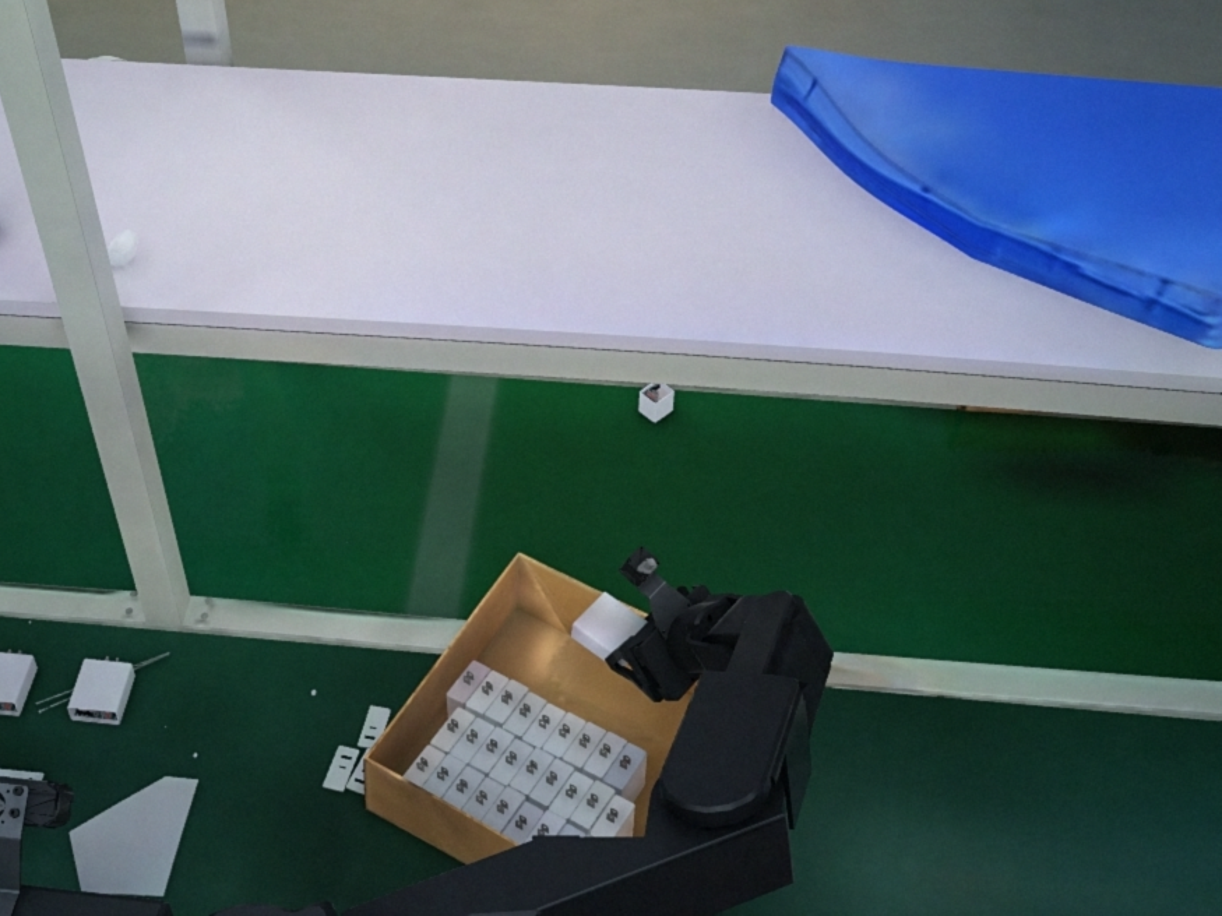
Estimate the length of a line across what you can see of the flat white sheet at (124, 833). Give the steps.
Physical size ≈ 10.8 cm
Edges: (75, 829), (179, 839)
Apparent size = √((179 - 75)² + (839 - 829)²) = 104 px
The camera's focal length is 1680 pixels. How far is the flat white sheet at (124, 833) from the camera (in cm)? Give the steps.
Depth = focal length · physical size / apparent size = 1680 · 10.8 / 104 = 174.5 cm
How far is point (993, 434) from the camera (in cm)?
206.4
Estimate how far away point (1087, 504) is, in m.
1.983
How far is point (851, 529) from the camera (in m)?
1.961
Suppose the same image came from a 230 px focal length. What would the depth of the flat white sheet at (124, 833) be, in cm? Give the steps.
Depth = focal length · physical size / apparent size = 230 · 10.8 / 104 = 23.9 cm
